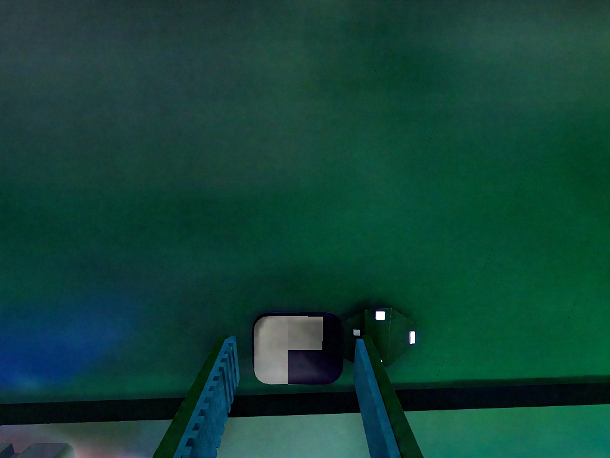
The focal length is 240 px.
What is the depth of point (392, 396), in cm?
7.9
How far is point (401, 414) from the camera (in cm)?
7.3
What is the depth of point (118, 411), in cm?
11.3
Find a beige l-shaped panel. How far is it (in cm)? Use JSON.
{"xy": [289, 358], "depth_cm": 11.6}
